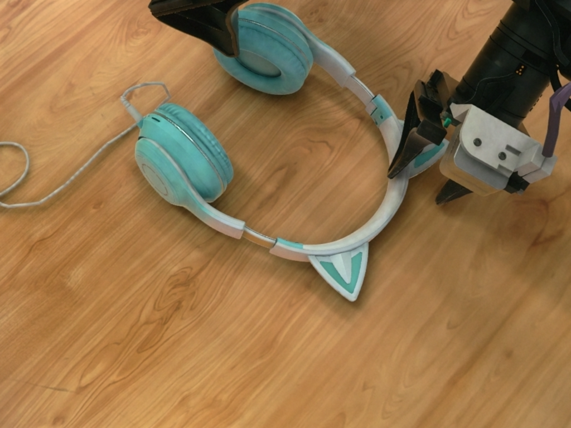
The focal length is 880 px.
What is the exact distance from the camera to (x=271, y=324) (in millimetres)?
732

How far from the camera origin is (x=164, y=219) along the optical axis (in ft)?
2.49

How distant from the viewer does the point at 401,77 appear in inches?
32.49

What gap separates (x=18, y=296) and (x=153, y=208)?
0.13 m

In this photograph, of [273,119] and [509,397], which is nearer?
[509,397]

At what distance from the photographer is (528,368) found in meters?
0.73

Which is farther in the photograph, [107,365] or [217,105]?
[217,105]

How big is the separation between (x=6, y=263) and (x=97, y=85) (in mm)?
182

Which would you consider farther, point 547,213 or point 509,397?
point 547,213

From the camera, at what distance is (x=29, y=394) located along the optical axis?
700mm

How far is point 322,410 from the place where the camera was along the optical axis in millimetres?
709

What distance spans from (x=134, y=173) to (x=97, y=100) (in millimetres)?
80

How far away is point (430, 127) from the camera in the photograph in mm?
640

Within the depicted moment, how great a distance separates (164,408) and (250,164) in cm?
22.5

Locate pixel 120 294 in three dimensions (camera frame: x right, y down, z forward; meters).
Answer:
(-0.137, 0.067, 0.734)

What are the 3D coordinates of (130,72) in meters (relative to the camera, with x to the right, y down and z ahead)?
(-0.142, -0.131, 0.810)

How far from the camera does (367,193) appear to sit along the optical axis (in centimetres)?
78.0
